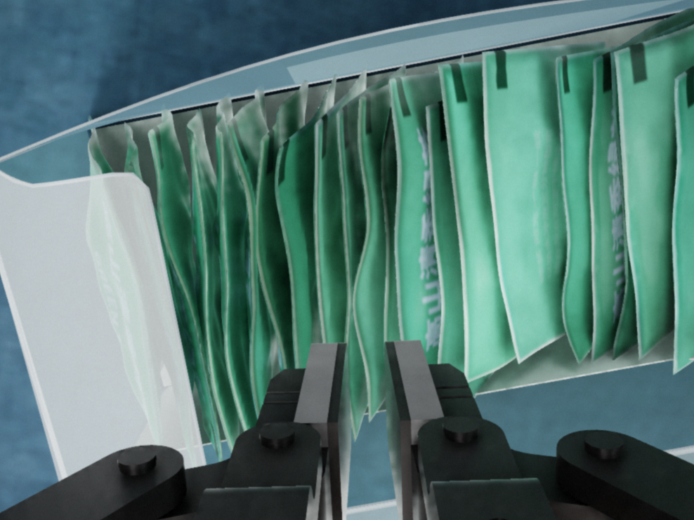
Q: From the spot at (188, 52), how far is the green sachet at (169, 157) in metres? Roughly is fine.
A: 0.07
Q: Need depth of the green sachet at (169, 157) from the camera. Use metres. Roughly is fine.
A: 0.20
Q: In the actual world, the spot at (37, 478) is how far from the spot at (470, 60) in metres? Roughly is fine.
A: 0.21
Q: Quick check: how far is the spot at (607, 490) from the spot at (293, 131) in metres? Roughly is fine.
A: 0.15
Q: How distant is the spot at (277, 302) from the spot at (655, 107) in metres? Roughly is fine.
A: 0.11
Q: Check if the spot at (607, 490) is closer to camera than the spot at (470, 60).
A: yes
